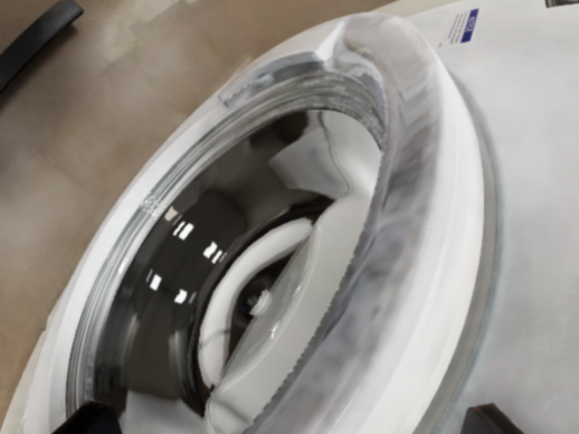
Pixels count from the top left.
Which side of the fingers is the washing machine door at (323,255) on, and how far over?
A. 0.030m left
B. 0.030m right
B
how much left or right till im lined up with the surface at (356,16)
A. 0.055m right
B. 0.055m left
A
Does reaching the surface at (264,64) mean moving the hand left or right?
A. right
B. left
B
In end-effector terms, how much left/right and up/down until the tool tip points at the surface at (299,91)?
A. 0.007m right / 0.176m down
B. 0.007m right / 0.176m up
B
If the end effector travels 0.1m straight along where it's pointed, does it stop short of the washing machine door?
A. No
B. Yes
B
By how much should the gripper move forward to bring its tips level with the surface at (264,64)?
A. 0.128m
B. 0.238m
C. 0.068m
B
